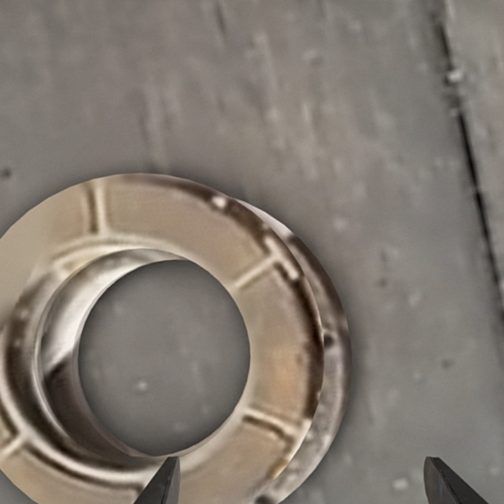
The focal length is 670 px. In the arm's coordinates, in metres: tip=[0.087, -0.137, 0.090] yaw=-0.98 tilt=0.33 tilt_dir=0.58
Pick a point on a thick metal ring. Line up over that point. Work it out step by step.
Thick metal ring: pixel (24, 409)
Going straight down, the gripper lands at: (287, 405)
Error right in the image ≈ -0.075 m
Error up in the image ≈ 0.000 m
Image right, in the arm's axes = (cos(yaw), sin(yaw)) = (cos(-0.98), sin(-0.98)) = (0.557, -0.830)
Image up, in the arm's axes = (-sin(yaw), cos(yaw)) = (0.830, 0.557)
Move = error right · image right + error up · image up = -0.075 · (0.557, -0.830) + 0.000 · (0.830, 0.557) = (-0.042, 0.062) m
New position = tip + move = (0.087, -0.137) + (-0.042, 0.062) = (0.045, -0.075) m
Distance to move = √((-0.042)² + 0.062²) = 0.075 m
Lined up before moving (within 0.02 m)? 0.075 ≥ 0.02, so no
